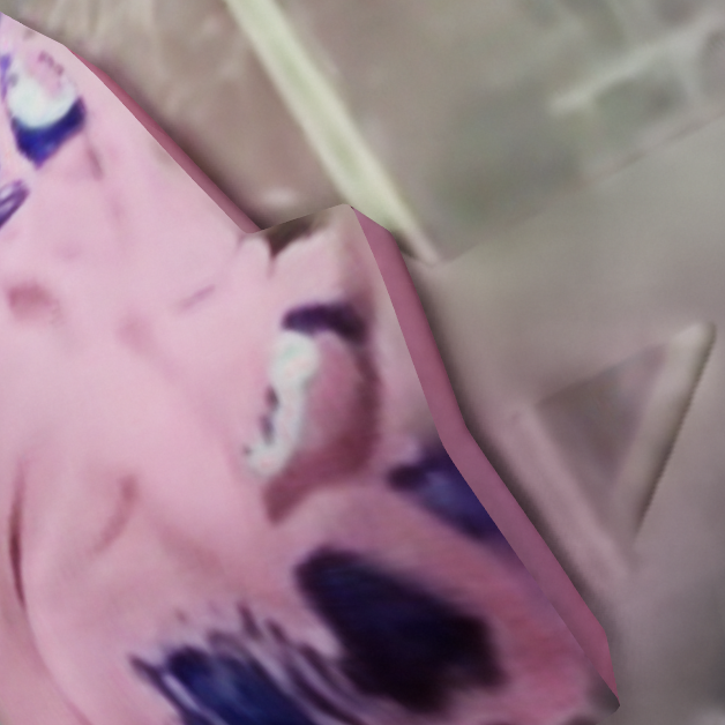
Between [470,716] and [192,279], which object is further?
[192,279]

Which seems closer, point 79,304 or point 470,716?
point 470,716

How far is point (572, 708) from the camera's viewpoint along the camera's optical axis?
8.0 cm

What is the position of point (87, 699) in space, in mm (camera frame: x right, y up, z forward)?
(-44, -50, 91)

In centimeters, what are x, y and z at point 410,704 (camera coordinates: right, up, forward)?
(0.5, -4.5, 8.3)

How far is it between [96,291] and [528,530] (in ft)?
0.251

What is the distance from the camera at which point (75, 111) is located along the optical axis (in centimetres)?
11.4

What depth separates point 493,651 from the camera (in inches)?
3.20

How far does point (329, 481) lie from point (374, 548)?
1.0 centimetres

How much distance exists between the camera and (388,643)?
8.2 cm

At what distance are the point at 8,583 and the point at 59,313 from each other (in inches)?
1.73

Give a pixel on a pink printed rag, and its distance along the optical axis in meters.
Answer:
(169, 363), 0.098 meters

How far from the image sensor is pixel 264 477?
0.293 ft

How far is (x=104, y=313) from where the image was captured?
0.104 meters

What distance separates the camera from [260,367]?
3.69 inches

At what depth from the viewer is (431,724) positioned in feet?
0.271

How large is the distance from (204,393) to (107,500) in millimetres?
22
